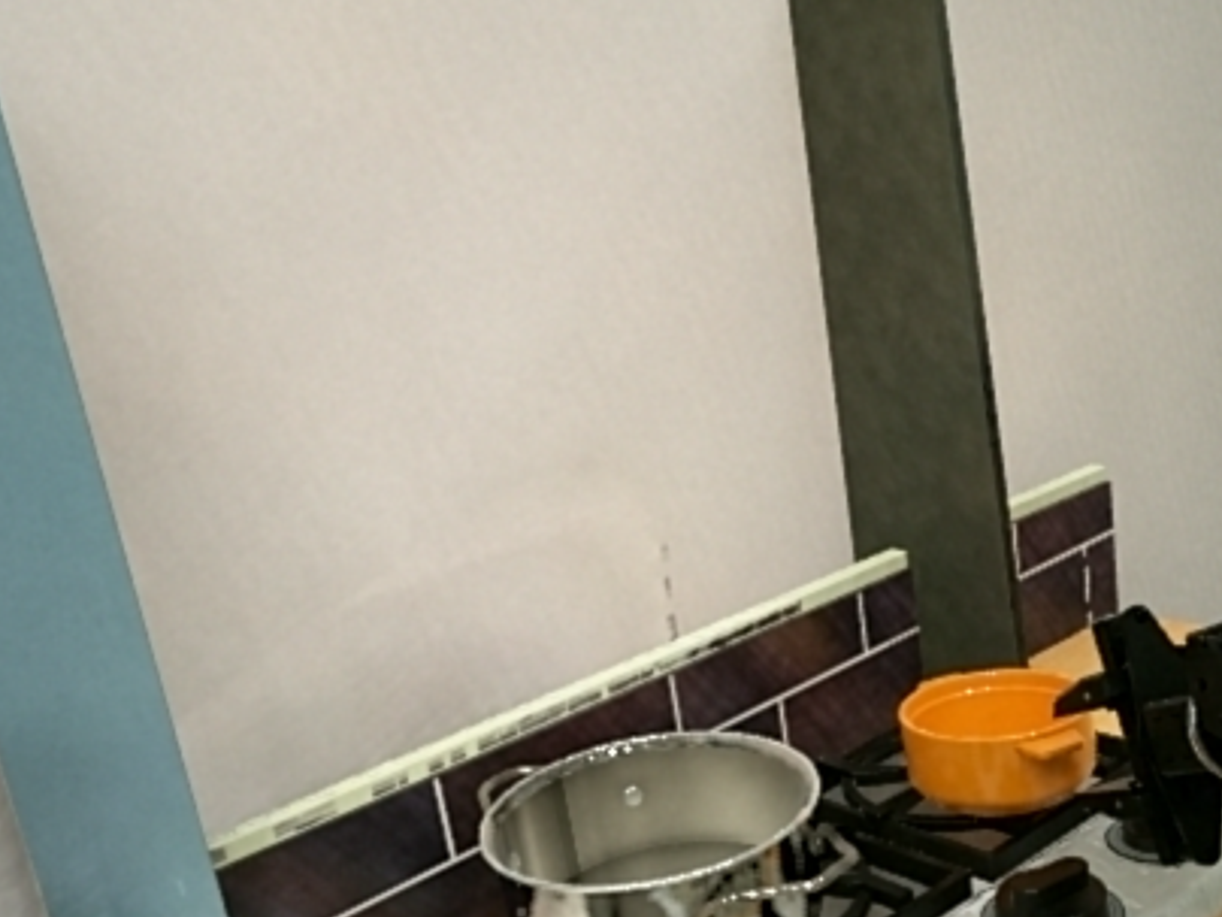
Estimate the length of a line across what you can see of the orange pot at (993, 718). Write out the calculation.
Actual span ≈ 8.7 cm
Edges: (904, 753), (1094, 732)
Span in pixels = √((1094 − 904)² + (753 − 732)²) = 191 px
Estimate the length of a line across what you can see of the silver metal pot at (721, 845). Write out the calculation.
Actual span ≈ 13.4 cm
Edges: (505, 910), (831, 826)
Span in pixels = √((831 − 505)² + (910 − 826)²) = 337 px
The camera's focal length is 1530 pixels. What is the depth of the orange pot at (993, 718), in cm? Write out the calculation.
Distance = focal length × actual span / span in pixels = 1530 × 8.7 / 191 = 69.7 cm
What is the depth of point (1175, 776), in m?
0.583
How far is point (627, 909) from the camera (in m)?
0.573
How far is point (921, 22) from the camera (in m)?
0.757
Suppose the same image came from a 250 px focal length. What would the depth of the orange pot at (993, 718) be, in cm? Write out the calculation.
Distance = focal length × actual span / span in pixels = 250 × 8.7 / 191 = 11.4 cm
